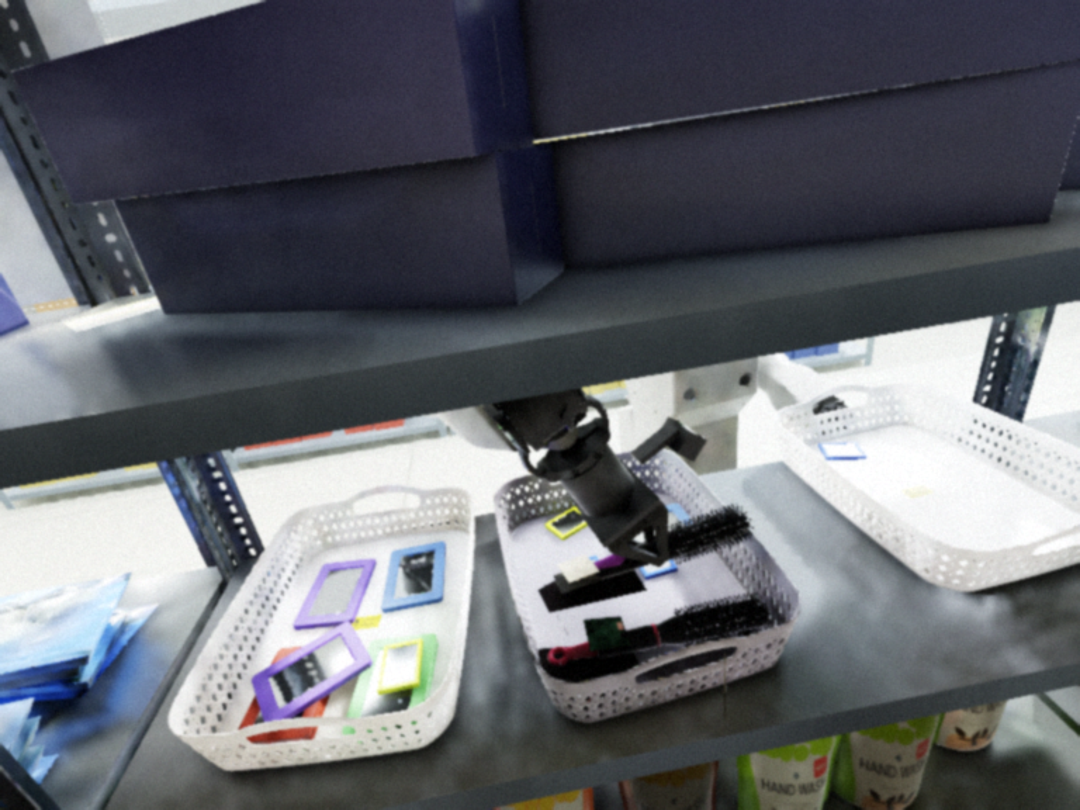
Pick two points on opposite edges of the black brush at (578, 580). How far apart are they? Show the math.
Actual size ≈ 11.5 cm
Edges: (538, 590), (647, 565)
Size in the image = √((647 − 538)² + (590 − 565)²) = 112 px
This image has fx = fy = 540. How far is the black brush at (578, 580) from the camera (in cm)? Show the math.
Distance from the camera = focal length × actual size / size in the image = 540 × 11.5 / 112 = 55.4 cm
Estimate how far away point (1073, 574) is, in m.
0.561
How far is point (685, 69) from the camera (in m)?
0.339
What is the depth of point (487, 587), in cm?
66.0
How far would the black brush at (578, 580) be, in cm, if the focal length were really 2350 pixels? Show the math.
Distance from the camera = focal length × actual size / size in the image = 2350 × 11.5 / 112 = 241.3 cm
